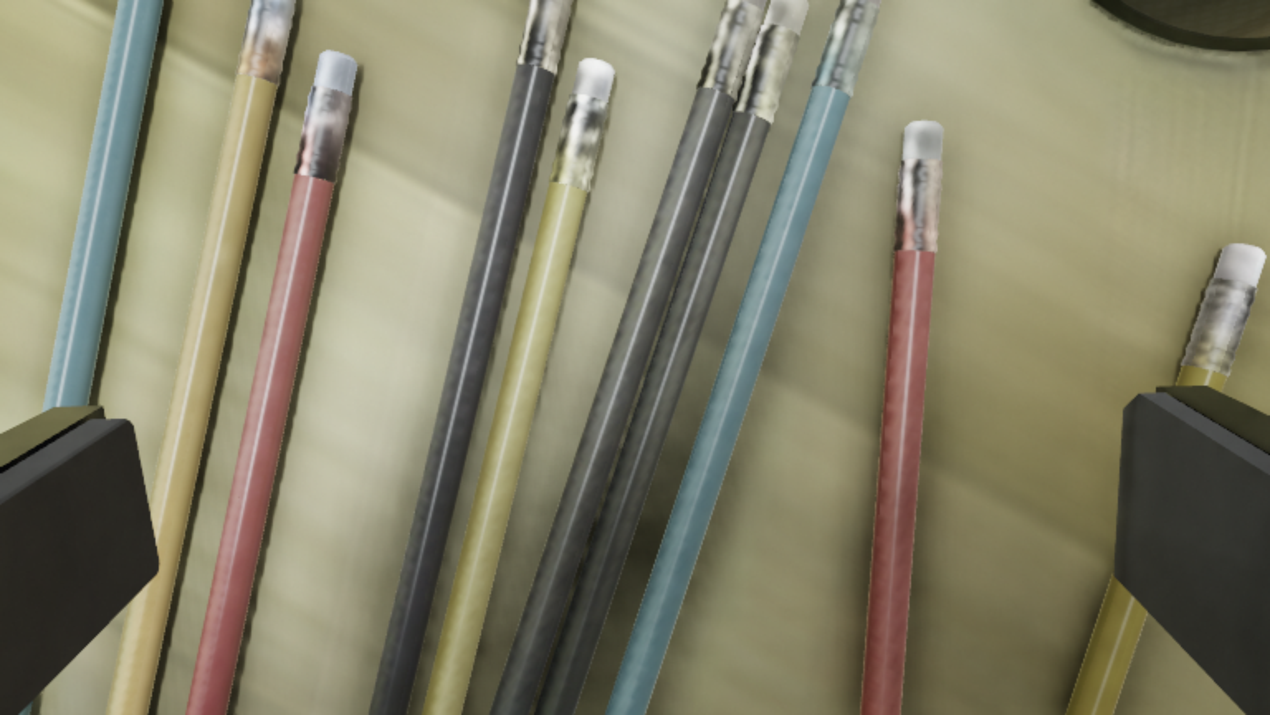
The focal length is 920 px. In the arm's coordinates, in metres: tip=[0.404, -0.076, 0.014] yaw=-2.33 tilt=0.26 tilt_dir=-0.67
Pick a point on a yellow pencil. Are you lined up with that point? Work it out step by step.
Yellow pencil: at (561, 204)
Where the gripper would land: (650, 404)
Offset right in the picture ≈ -0.015 m
Offset up in the picture ≈ 0.035 m
Picture right, in the arm's axes = (cos(yaw), sin(yaw)) = (cos(-2.33), sin(-2.33)) = (-0.688, -0.725)
Picture up, in the arm's axes = (-sin(yaw), cos(yaw)) = (0.725, -0.688)
Move = offset right × picture right + offset up × picture up = -0.015 × (-0.688, -0.725) + 0.035 × (0.725, -0.688) = (0.036, -0.013) m
Target = tip + move = (0.404, -0.076) + (0.036, -0.013) = (0.440, -0.089) m
Distance to move = √(0.036² + (-0.013)²) = 0.038 m
Lined up (within 0.02 m)? 0.038 ≥ 0.02, so no
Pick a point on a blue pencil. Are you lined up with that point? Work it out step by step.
Blue pencil: at (801, 164)
Where the gripper would land: (650, 404)
Offset right in the picture ≈ 0.027 m
Offset up in the picture ≈ 0.041 m
Picture right, in the arm's axes = (cos(yaw), sin(yaw)) = (cos(-2.33), sin(-2.33)) = (-0.688, -0.725)
Picture up, in the arm's axes = (-sin(yaw), cos(yaw)) = (0.725, -0.688)
Move = offset right × picture right + offset up × picture up = 0.027 × (-0.688, -0.725) + 0.041 × (0.725, -0.688) = (0.011, -0.048) m
Target = tip + move = (0.404, -0.076) + (0.011, -0.048) = (0.415, -0.124) m
Distance to move = √(0.011² + (-0.048)²) = 0.049 m
Lined up (within 0.02 m)? 0.049 ≥ 0.02, so no
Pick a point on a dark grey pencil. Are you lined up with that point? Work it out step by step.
Dark grey pencil: at (614, 407)
Where the gripper would land: (650, 404)
Offset right in the picture ≈ -0.006 m
Offset up in the picture ≈ -0.001 m
Picture right, in the arm's axes = (cos(yaw), sin(yaw)) = (cos(-2.33), sin(-2.33)) = (-0.688, -0.725)
Picture up, in the arm's axes = (-sin(yaw), cos(yaw)) = (0.725, -0.688)
Move = offset right × picture right + offset up × picture up = -0.006 × (-0.688, -0.725) + (-0.001) × (0.725, -0.688) = (0.003, 0.005) m
Target = tip + move = (0.404, -0.076) + (0.003, 0.005) = (0.407, -0.071) m
Distance to move = √(0.003² + 0.005²) = 0.006 m
Lined up (within 0.02 m)? 0.006 < 0.02, so yes
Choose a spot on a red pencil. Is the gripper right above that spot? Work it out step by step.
Red pencil: at (905, 379)
Where the gripper would land: (650, 404)
Offset right in the picture ≈ 0.045 m
Offset up in the picture ≈ 0.003 m
Picture right, in the arm's axes = (cos(yaw), sin(yaw)) = (cos(-2.33), sin(-2.33)) = (-0.688, -0.725)
Picture up, in the arm's axes = (-sin(yaw), cos(yaw)) = (0.725, -0.688)
Move = offset right × picture right + offset up × picture up = 0.045 × (-0.688, -0.725) + 0.003 × (0.725, -0.688) = (-0.029, -0.035) m
Target = tip + move = (0.404, -0.076) + (-0.029, -0.035) = (0.375, -0.111) m
Distance to move = √((-0.029)² + (-0.035)²) = 0.045 m
Lined up (within 0.02 m)? 0.045 ≥ 0.02, so no
